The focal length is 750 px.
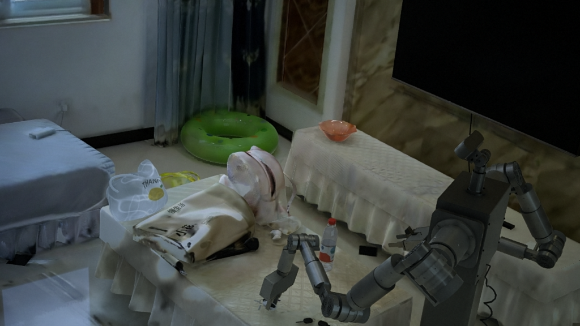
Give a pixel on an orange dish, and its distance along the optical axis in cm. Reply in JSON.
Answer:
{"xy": [333, 133], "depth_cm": 442.7}

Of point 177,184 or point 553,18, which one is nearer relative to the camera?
point 553,18

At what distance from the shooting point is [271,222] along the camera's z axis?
3321 mm

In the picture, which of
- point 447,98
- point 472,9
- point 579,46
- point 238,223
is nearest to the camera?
point 238,223

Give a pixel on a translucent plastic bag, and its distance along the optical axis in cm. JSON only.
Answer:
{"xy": [137, 198], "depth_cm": 326.9}

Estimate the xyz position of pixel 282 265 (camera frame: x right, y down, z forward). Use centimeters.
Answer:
(-2.7, 35.8, 263.4)

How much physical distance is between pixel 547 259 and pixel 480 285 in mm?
459

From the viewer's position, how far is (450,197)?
2361mm

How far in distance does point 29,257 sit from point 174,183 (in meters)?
0.868

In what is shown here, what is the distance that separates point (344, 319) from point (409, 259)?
378 millimetres

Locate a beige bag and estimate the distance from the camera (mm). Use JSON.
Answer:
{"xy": [224, 215], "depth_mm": 3163}

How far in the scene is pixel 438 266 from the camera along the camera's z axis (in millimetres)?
2095

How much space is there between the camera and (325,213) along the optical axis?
4.409 meters

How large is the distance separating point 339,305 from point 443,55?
2.079m

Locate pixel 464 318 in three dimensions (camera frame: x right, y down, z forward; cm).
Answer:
(58.2, 52.0, 250.2)

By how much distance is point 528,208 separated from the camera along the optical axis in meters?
2.771

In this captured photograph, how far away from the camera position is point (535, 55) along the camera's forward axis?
3.568 m

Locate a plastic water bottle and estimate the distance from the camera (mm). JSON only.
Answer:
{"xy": [328, 261], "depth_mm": 3049}

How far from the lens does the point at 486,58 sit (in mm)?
3802

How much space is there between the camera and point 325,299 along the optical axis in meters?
2.385

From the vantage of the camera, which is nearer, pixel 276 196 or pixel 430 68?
pixel 276 196
